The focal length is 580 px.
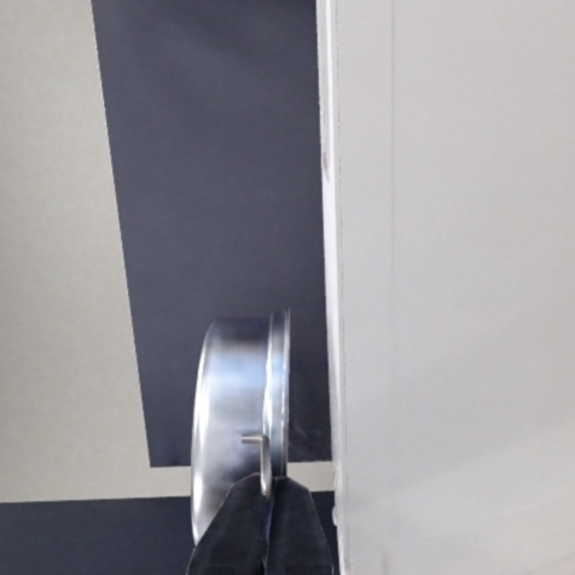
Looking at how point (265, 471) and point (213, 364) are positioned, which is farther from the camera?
point (213, 364)

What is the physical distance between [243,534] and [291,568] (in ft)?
0.06

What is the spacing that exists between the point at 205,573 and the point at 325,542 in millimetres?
29

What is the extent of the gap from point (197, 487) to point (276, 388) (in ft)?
0.13

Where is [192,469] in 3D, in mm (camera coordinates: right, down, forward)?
(-30, 57, 186)

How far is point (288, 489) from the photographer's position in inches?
6.55

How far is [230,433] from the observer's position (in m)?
0.18

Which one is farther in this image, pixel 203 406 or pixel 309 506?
pixel 203 406

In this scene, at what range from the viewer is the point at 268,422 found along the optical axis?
18.4cm

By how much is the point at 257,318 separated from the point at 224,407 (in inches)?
1.80

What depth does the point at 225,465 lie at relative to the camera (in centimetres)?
18.4

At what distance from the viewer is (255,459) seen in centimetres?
18.4

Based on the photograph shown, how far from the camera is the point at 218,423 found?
186 mm

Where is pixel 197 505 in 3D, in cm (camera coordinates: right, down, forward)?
(-2.8, 6.8, 18.6)

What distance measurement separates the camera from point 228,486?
18.4 centimetres

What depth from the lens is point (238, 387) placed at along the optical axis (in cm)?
19.1

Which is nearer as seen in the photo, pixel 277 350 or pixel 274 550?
pixel 274 550
